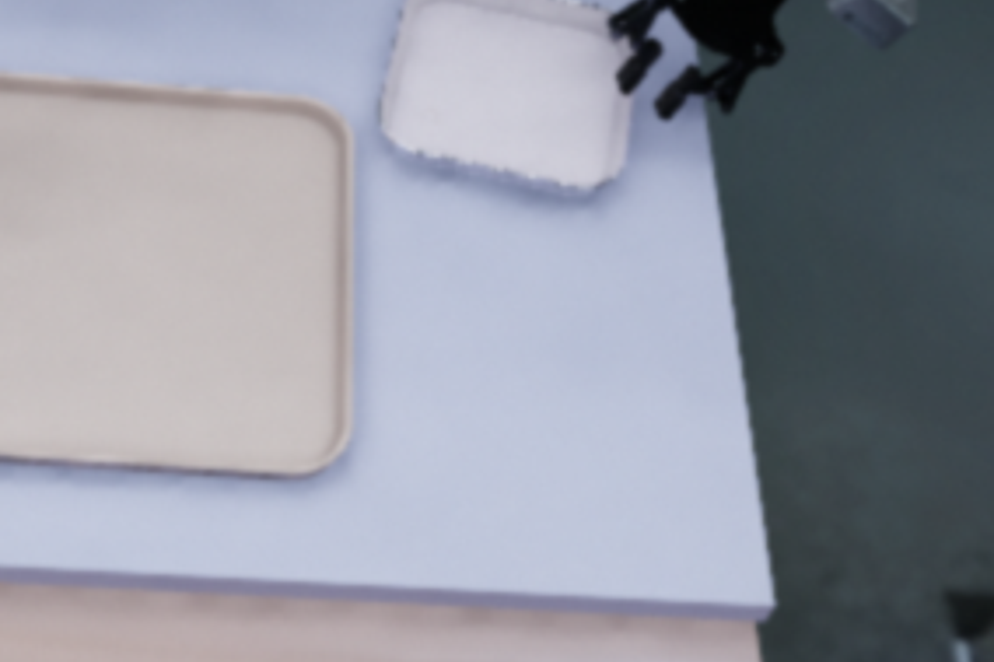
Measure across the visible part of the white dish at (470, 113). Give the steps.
True size ≈ 15.1 cm
Opposite edges: (389, 57), (632, 111)
Size in pixels = √((632 − 389)² + (111 − 57)²) = 249 px
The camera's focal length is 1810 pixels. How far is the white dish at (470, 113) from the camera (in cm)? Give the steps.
Distance = focal length × true size / size in pixels = 1810 × 15.1 / 249 = 109.8 cm
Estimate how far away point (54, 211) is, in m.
1.028
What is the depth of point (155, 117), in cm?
107.1
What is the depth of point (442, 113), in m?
1.096
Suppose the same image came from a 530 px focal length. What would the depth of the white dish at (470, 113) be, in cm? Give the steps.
Distance = focal length × true size / size in pixels = 530 × 15.1 / 249 = 32.1 cm
